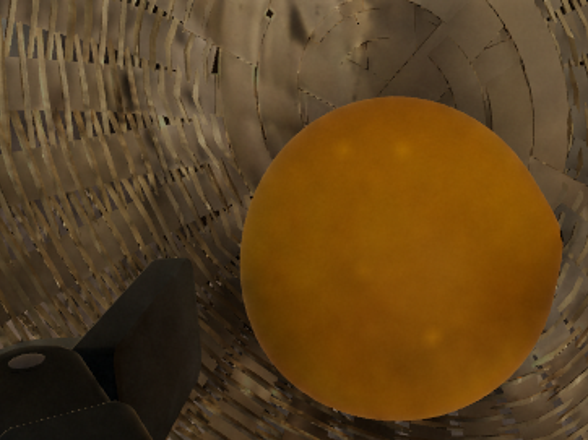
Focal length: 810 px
- Figure out whether pixel (242, 184) lies left or right of the hand.
A. left B. right
- A
- Should the TCP slide left or right to align with pixel (207, 112)?
A. left B. right
- A
- What lateral correction lines the TCP up with pixel (442, 10)?
- Right: 0.7 centimeters
- Along the line the hand is pointing, how far ahead of the fingertips does pixel (442, 10) lie?
A. 1.7 centimeters B. 2.7 centimeters C. 1.0 centimeters
- B
